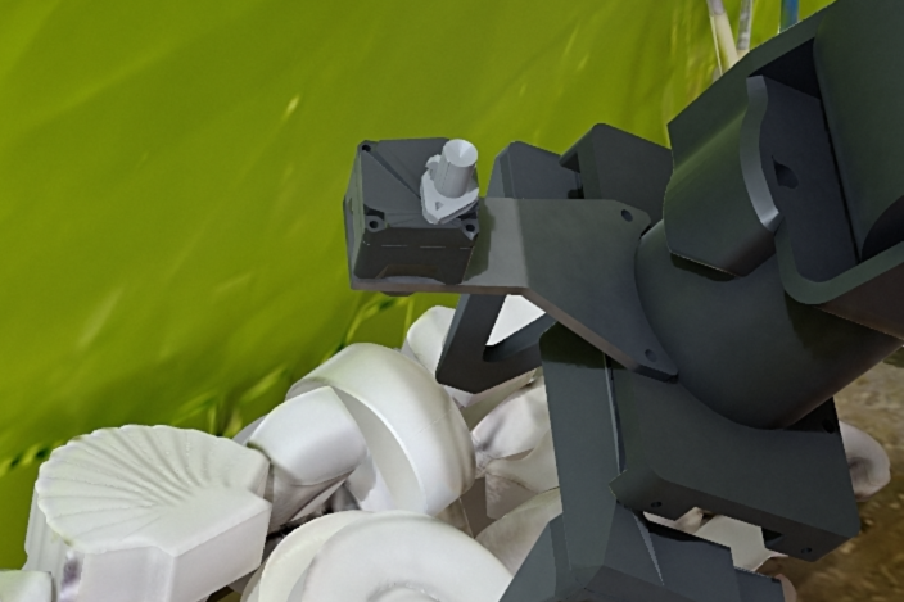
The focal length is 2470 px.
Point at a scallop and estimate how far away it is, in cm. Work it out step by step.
Position in the image: (191, 526)
Endpoints: (29, 517), (268, 527)
Span in pixels = sqrt((268 - 29)^2 + (527 - 517)^2) = 239 px
Physical span ≈ 6.8 cm
Distance = focal length * physical span / span in pixels = 2470 * 6.8 / 239 = 70.3 cm
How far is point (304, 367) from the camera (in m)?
0.83
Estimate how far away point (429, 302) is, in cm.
88.4
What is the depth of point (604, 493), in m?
0.56
